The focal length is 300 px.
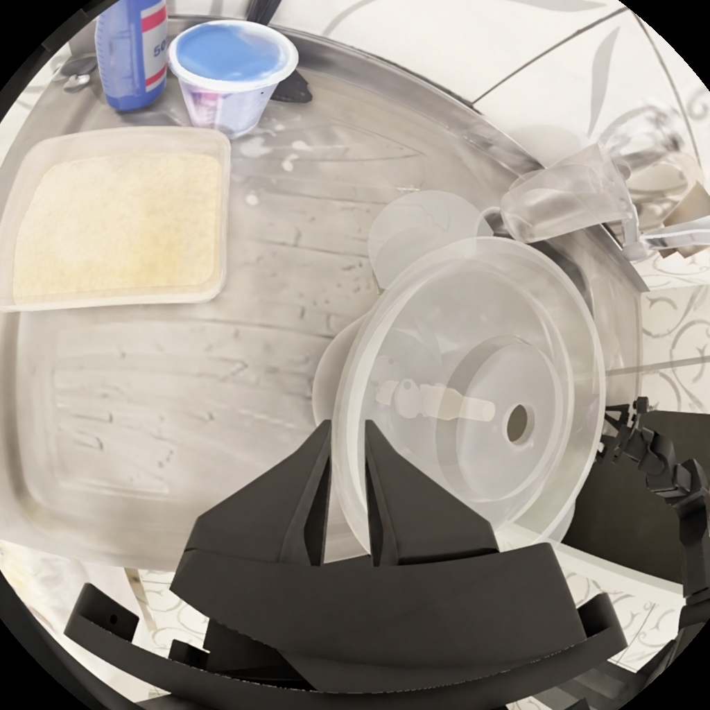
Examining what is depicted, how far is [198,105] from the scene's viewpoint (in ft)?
0.552

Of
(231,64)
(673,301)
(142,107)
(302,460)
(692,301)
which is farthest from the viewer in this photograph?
(673,301)

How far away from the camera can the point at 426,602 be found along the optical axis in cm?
3.6

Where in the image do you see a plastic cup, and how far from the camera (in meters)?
(217, 84), 0.142 meters

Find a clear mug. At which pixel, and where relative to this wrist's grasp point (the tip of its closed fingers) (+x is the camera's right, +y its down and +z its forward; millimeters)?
[527,218], offset (244, -222, 228)

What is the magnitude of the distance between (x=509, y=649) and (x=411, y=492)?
0.040m

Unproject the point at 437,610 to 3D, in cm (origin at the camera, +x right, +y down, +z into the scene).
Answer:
(1.3, 4.0, 3.5)

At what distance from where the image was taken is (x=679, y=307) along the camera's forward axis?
62.6 centimetres

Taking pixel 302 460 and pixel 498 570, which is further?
pixel 302 460

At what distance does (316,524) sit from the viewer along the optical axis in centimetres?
9.4

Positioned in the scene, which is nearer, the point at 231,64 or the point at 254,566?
the point at 254,566

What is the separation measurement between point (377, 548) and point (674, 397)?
1.235 metres

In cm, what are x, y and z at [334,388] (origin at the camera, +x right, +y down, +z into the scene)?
(-1.1, 1.8, 16.4)

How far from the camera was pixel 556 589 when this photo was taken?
0.105 feet

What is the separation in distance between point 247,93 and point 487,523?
0.943 feet

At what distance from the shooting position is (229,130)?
0.213 metres

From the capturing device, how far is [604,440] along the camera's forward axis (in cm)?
42.1

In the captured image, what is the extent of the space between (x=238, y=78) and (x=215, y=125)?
0.056m

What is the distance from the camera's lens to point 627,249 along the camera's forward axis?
29.4 centimetres
